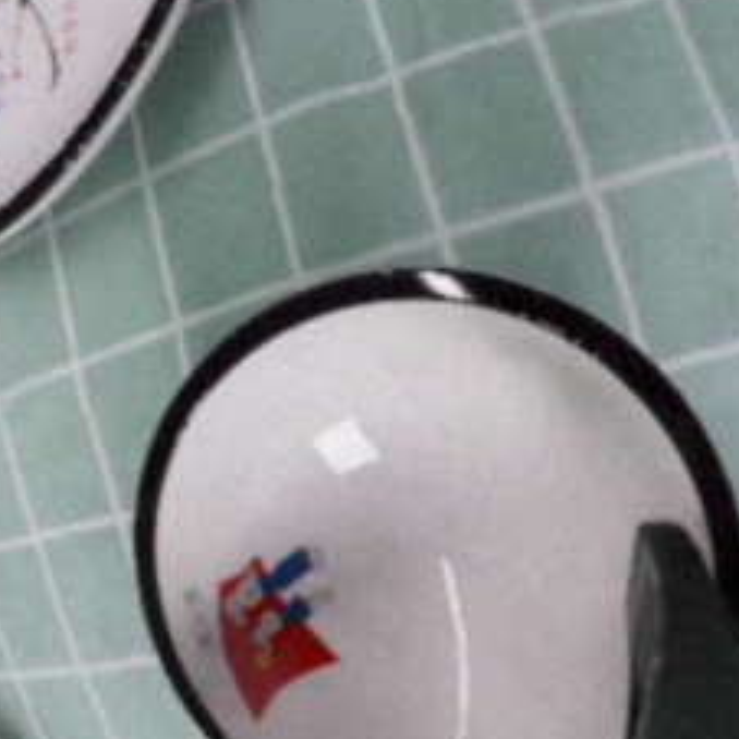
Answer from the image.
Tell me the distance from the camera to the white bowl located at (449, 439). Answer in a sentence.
The white bowl located at (449, 439) is at a depth of 15 cm.
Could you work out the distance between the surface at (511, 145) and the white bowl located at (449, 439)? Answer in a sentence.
The surface at (511, 145) and the white bowl located at (449, 439) are 8 cm apart.
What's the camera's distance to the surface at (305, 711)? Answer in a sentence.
From the look of it, the surface at (305, 711) is 14 cm from the camera.
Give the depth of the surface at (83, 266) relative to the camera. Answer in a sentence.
Seen from the camera, the surface at (83, 266) lies at a depth of 20 cm.
